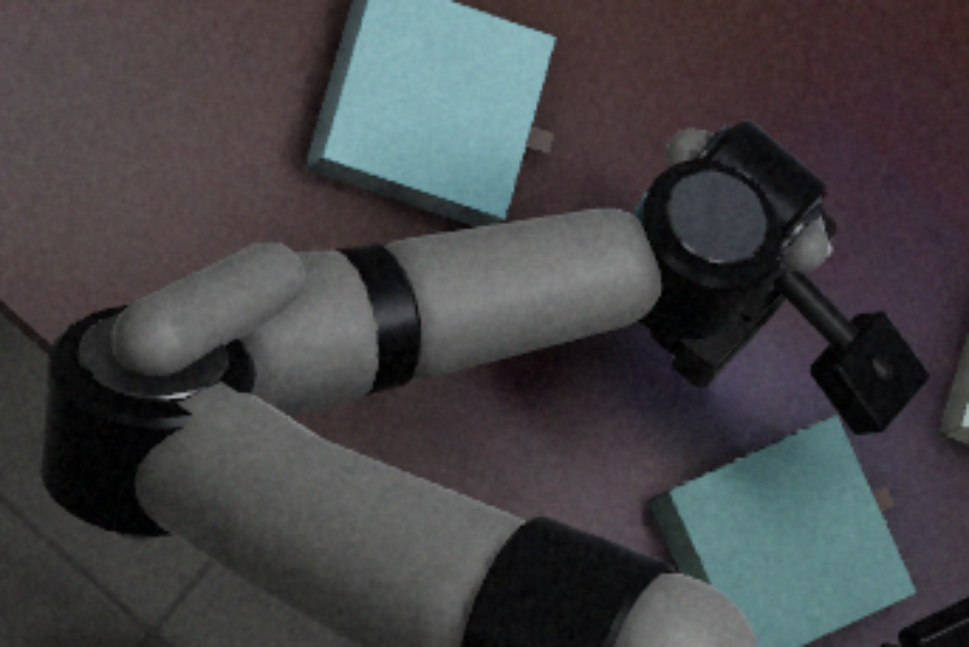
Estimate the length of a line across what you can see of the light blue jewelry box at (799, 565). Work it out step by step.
True size ~ 9.3 cm
Edge pixels: (748, 453), (830, 632)
Apparent size = sqrt((830 - 748)**2 + (632 - 453)**2) = 197 px
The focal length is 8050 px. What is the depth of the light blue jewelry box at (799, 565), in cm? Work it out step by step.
Depth = focal length * true size / apparent size = 8050 * 9.3 / 197 = 380.0 cm
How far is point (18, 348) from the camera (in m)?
4.53
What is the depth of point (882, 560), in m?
3.83
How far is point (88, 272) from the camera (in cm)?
378.1
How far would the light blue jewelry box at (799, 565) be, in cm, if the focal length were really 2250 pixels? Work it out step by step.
Depth = focal length * true size / apparent size = 2250 * 9.3 / 197 = 106.2 cm
